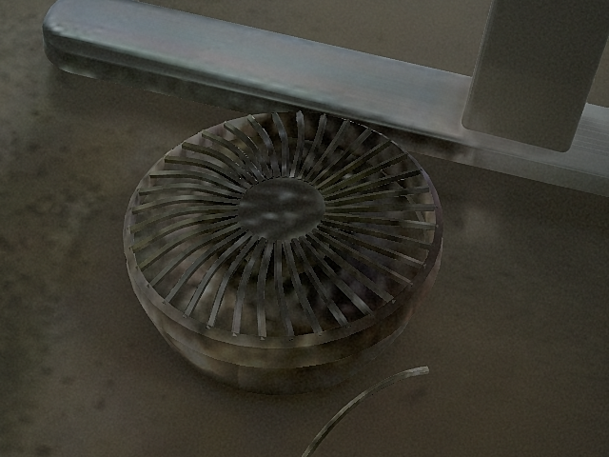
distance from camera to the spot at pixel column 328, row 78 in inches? 42 inches.
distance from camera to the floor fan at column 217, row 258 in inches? 37 inches.
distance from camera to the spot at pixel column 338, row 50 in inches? 43 inches.
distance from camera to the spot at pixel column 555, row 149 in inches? 41 inches.
